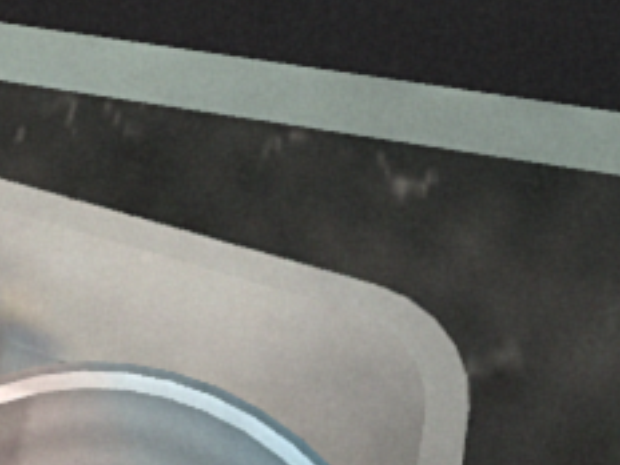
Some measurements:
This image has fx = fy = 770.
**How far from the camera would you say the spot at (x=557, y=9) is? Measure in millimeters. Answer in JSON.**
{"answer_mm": 108}

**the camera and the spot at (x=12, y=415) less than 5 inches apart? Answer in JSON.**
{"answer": true}

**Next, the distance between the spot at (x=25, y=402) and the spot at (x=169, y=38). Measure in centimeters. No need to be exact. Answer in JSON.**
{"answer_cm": 6}

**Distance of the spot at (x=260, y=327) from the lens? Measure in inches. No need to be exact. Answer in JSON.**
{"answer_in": 8}

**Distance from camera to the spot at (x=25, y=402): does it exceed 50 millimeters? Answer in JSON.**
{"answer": true}

